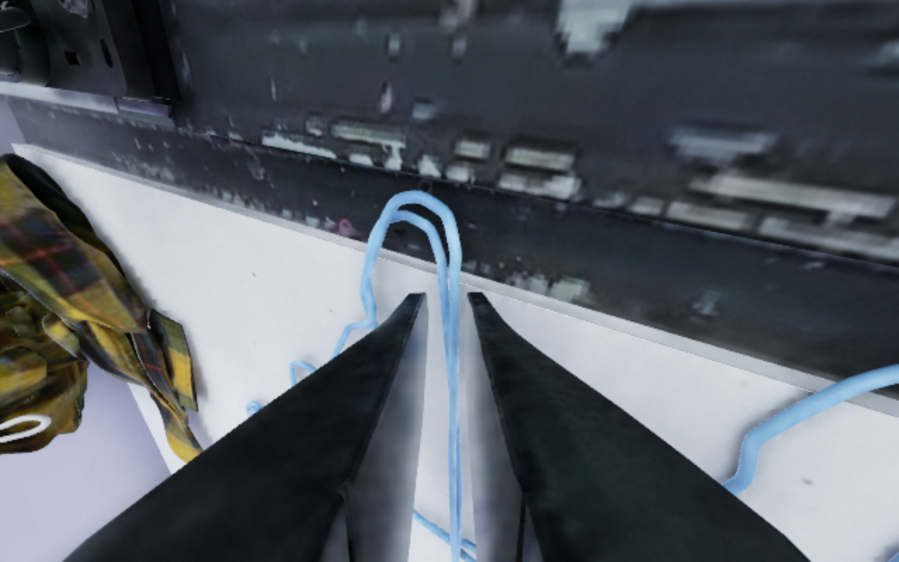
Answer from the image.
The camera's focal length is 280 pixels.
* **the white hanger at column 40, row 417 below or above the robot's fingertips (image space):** below
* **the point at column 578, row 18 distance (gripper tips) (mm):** 98
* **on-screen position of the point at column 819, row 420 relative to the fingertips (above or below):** below
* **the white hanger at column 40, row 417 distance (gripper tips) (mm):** 420
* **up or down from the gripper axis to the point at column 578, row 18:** up
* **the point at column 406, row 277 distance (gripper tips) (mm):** 52
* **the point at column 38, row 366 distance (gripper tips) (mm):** 435
